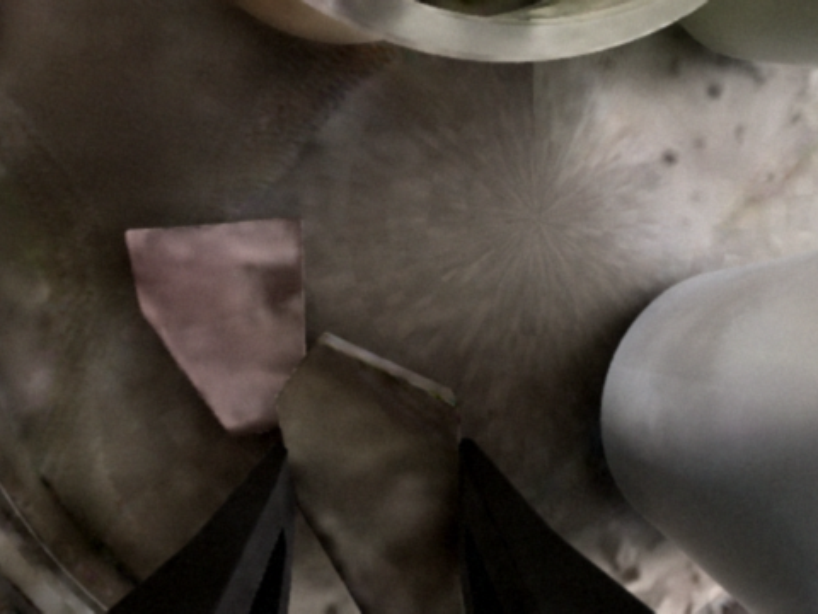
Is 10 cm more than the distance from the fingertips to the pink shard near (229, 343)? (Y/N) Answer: Y
